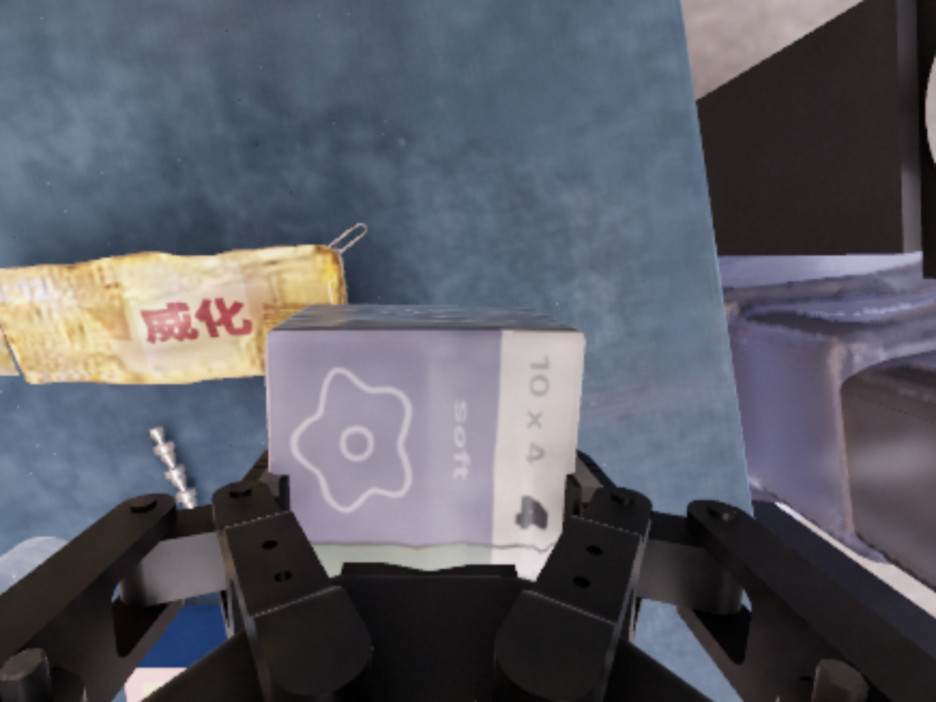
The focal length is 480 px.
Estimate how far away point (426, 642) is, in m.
0.068
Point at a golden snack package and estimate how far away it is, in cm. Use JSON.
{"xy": [164, 301], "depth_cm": 22.4}
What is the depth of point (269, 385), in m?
0.114
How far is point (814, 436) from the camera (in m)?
0.412
